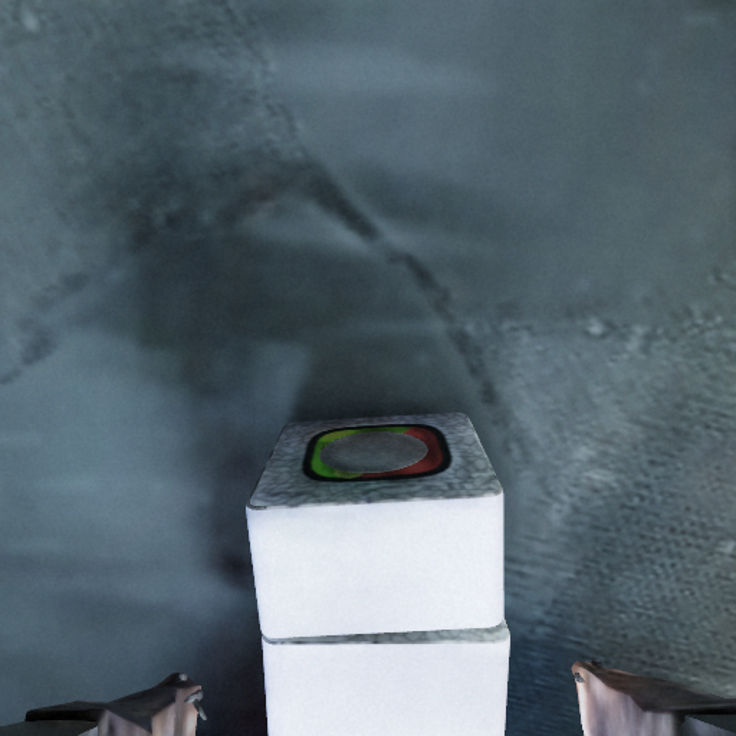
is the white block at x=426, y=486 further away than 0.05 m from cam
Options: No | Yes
Yes
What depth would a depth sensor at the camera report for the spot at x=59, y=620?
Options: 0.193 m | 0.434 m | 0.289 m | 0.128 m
0.128 m
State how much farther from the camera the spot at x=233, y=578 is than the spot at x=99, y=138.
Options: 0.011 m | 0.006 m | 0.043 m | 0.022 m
0.022 m
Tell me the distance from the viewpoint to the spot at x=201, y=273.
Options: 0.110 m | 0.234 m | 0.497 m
0.110 m
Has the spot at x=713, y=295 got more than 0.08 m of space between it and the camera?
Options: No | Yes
Yes
